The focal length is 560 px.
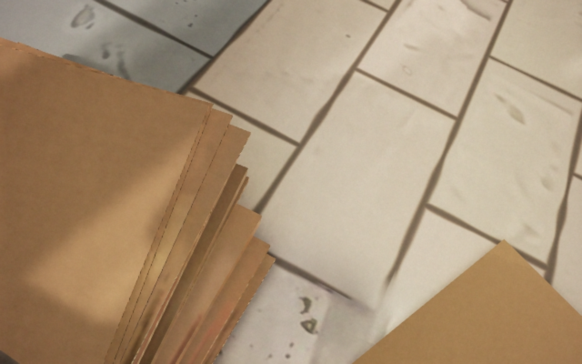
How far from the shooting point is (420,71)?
0.652 metres

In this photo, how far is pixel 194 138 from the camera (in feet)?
1.444

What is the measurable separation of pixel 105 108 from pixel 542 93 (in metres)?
0.510

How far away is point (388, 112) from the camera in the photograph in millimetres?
603

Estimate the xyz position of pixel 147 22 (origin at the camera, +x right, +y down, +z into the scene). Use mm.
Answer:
(-157, -176, 610)

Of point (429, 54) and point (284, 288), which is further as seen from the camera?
point (429, 54)

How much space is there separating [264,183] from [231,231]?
83 mm

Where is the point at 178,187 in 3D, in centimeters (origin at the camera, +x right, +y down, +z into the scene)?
(-8.4, 0.4, 41.5)

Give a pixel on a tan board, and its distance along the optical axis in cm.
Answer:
(115,348), 34.1 cm

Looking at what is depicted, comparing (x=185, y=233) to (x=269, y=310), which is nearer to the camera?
(x=185, y=233)

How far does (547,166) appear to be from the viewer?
60.2 cm

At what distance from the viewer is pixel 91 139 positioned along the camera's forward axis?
0.421 meters

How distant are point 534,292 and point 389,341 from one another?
15.3 cm

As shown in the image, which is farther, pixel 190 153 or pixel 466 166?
pixel 466 166

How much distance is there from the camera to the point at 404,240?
20.11 inches

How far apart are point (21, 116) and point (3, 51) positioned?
7.2cm

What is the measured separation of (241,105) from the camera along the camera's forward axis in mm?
568

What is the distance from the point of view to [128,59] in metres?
0.573
